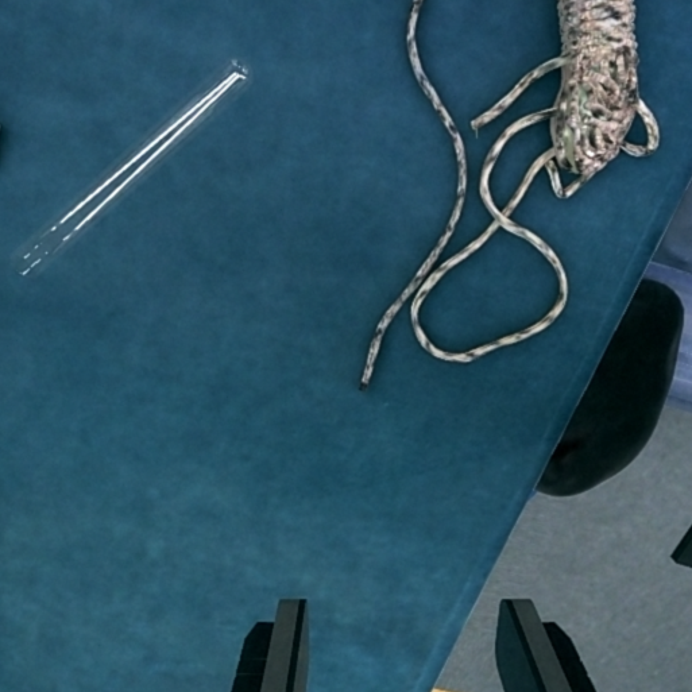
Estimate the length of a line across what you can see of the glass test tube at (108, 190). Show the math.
Physical size ≈ 19.2 cm
Opposite edges: (19, 272), (249, 63)
Size in pixels = √((249 − 19)² + (272 − 63)²) = 311 px
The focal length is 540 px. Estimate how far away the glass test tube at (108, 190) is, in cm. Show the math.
Distance from the camera = focal length × physical size / size in pixels = 540 × 19.2 / 311 = 33.3 cm
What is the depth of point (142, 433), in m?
0.402
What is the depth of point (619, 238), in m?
0.355
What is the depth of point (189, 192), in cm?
34.4
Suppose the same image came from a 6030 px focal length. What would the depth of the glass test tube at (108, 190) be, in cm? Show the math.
Distance from the camera = focal length × physical size / size in pixels = 6030 × 19.2 / 311 = 372.3 cm
